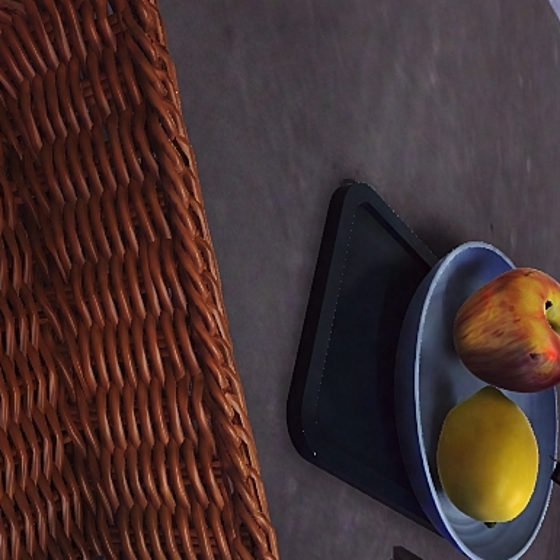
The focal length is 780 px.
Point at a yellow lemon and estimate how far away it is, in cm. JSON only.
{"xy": [495, 472], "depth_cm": 42.6}
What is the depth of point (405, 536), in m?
0.456
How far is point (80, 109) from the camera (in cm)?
25.4
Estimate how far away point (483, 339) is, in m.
0.454
